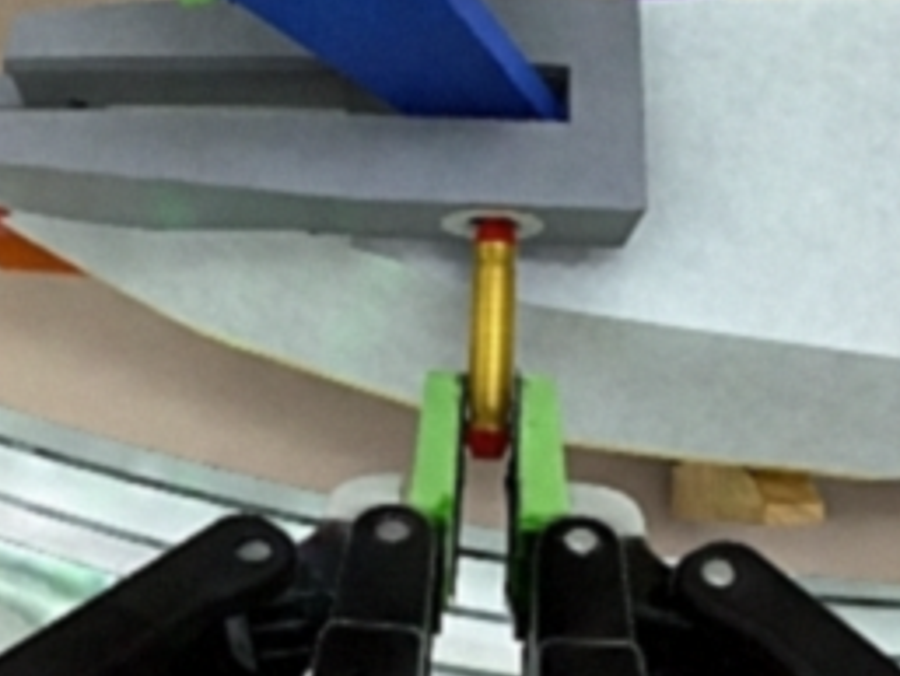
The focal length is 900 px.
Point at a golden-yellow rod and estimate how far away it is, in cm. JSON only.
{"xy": [499, 232], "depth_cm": 16.5}
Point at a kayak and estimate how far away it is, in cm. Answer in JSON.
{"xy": [754, 246], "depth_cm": 18.0}
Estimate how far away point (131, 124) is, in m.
0.16
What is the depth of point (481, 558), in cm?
43.3
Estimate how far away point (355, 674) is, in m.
0.09
